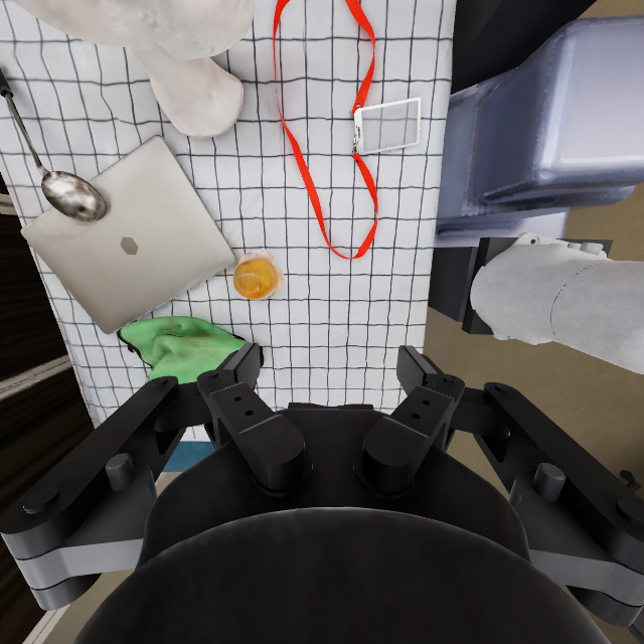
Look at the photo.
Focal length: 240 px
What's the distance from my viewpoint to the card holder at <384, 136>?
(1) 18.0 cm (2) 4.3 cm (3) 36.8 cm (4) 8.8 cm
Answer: 3
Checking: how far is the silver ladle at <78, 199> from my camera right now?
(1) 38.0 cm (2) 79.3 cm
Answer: 1
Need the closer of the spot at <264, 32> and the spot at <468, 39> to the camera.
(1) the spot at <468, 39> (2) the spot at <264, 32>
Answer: 2
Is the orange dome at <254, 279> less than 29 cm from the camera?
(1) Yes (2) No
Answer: 2
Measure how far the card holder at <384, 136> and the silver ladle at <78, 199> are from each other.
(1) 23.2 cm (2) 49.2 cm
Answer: 2
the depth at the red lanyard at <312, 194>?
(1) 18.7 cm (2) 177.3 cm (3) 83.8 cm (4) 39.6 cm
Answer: 4
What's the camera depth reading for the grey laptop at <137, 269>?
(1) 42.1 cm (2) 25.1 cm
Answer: 1
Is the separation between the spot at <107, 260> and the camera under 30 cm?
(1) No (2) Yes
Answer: 1
